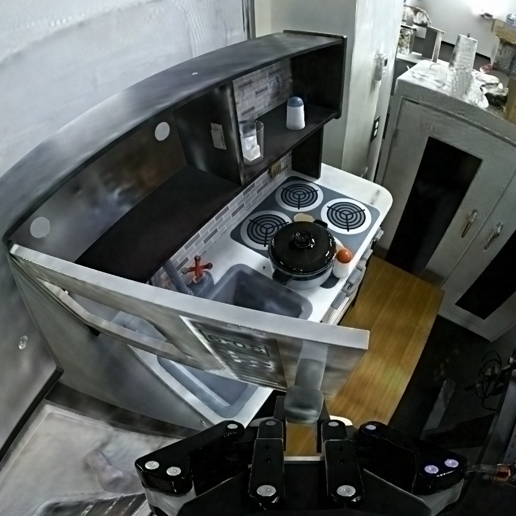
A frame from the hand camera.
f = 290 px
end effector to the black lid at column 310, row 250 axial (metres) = 0.32
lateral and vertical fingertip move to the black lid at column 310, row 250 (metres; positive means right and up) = [+0.02, +0.14]
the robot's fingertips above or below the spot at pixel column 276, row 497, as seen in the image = above
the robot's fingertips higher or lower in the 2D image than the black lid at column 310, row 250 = lower
